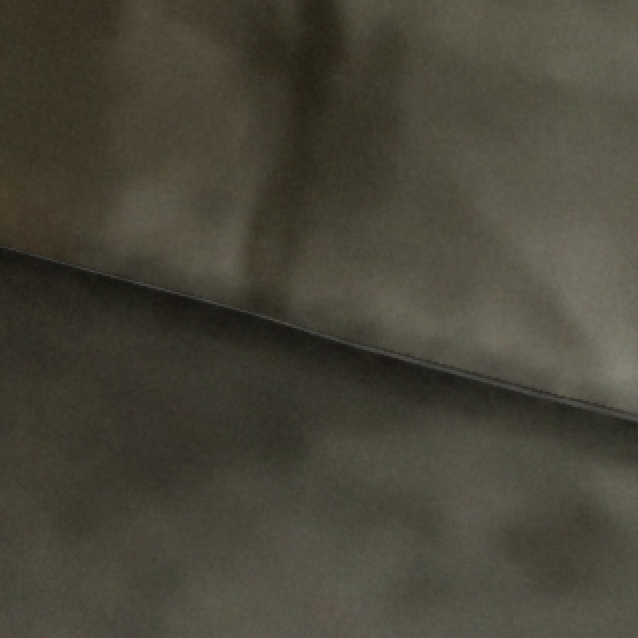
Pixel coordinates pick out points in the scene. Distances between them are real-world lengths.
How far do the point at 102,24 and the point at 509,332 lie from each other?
106 mm

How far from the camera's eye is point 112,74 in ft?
0.782

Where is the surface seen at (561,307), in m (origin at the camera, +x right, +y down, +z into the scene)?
(0.045, -0.002, 0.216)

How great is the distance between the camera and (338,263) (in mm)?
219

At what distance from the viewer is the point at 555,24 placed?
24.8 cm

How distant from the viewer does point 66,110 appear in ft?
0.768

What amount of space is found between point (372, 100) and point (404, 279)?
0.042m

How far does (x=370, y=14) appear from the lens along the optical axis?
0.248 meters

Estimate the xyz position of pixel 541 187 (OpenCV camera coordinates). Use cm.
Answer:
(4.3, -2.6, 22.8)

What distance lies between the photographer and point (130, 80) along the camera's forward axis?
23.8 centimetres

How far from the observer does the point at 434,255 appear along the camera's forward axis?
0.723 ft

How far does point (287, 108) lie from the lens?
236 millimetres

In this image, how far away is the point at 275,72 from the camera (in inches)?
9.45

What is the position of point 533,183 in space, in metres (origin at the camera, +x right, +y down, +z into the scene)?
(0.042, -0.026, 0.229)
